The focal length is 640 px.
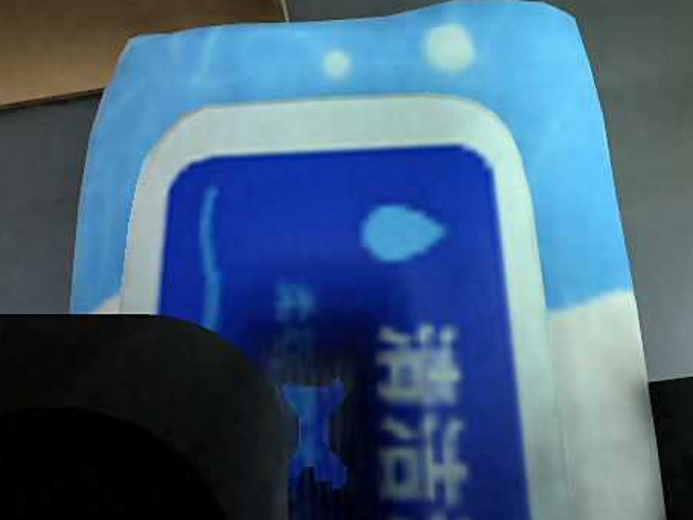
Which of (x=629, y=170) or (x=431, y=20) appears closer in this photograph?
(x=431, y=20)

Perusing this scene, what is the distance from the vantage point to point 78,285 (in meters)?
0.105

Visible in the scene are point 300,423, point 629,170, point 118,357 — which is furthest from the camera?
point 629,170

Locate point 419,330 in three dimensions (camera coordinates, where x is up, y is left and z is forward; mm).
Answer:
(-10, -10, 88)

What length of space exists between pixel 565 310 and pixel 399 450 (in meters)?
0.032

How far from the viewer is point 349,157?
0.319 feet

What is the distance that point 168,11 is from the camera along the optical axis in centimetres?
19.1

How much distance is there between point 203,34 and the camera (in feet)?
0.365

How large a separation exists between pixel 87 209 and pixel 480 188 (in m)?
0.067

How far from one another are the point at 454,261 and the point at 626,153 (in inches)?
4.41

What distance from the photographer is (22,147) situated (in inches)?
7.07

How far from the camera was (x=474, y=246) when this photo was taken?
0.301 ft

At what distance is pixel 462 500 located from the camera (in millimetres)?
81

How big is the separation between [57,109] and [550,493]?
16.6cm

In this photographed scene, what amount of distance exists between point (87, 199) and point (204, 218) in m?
0.029

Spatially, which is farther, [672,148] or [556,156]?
[672,148]

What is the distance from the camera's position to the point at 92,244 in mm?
107

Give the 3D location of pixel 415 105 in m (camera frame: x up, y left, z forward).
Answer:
(0.024, -0.011, 0.100)

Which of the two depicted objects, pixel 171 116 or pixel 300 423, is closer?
pixel 300 423

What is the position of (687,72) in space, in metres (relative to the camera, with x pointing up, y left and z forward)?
(0.054, -0.099, 0.188)

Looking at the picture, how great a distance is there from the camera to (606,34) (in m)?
0.192

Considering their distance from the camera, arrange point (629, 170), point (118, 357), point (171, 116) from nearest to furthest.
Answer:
1. point (118, 357)
2. point (171, 116)
3. point (629, 170)
